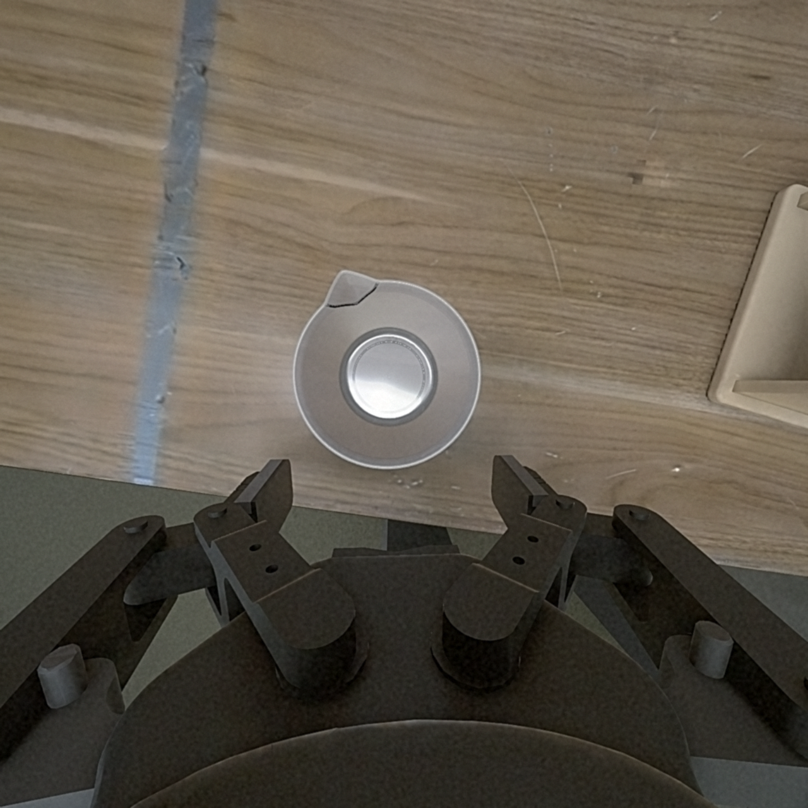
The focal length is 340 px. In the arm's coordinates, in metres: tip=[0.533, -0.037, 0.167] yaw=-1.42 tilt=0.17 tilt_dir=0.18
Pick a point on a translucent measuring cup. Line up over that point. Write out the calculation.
Translucent measuring cup: pixel (396, 368)
Where the gripper would land: (392, 438)
Error right in the picture ≈ 0.003 m
Error up in the picture ≈ 0.047 m
Picture right, in the arm's axes = (cos(yaw), sin(yaw)) = (cos(-1.42), sin(-1.42)) = (0.150, -0.989)
Picture up, in the arm's axes = (-sin(yaw), cos(yaw)) = (0.989, 0.150)
Move = error right * picture right + error up * picture up = 0.003 * (0.150, -0.989) + 0.047 * (0.989, 0.150) = (0.047, 0.004) m
Target = tip + move = (0.533, -0.037) + (0.047, 0.004) = (0.580, -0.033) m
Length of the move = sqrt(0.047^2 + 0.004^2) = 0.047 m
Lined up before moving (within 0.02 m)? 0.047 >= 0.02, so no
